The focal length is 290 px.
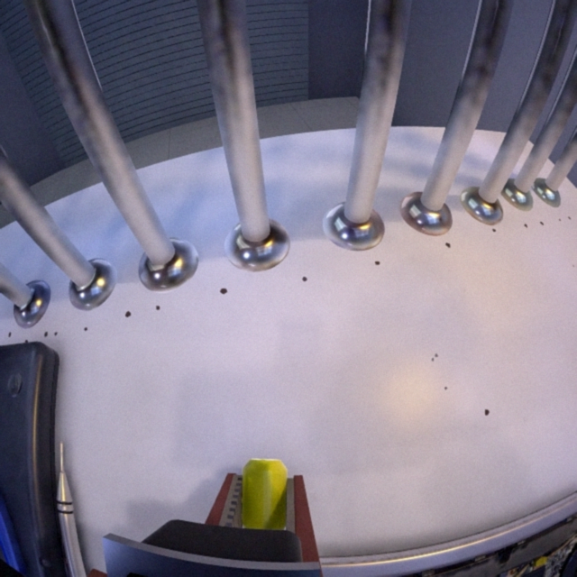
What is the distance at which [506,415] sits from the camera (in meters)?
0.149

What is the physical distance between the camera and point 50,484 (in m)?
0.121

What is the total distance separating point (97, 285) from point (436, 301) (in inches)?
10.33

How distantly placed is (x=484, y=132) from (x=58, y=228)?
54.6 cm

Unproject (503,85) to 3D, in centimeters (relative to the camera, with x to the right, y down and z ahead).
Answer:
(117.3, -110.9, 100.5)

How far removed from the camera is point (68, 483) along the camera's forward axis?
130 mm

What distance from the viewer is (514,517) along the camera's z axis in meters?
0.109

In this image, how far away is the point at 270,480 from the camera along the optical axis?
96mm

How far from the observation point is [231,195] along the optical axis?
0.852 ft

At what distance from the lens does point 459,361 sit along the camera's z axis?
0.172 meters

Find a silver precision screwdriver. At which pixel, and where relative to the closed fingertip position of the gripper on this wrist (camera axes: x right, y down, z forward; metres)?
(66,496), offset (-0.138, 0.051, 0.015)

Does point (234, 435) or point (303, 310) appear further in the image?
point (303, 310)

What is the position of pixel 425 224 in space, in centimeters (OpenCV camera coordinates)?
(11.6, -5.5, 22.5)

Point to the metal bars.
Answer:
(78, 96)

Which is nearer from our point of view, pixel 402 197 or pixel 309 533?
pixel 309 533

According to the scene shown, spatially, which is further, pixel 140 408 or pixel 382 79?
pixel 140 408

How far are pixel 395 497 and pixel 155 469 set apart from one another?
145 millimetres

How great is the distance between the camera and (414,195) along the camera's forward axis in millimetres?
237

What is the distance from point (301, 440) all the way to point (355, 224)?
156 mm
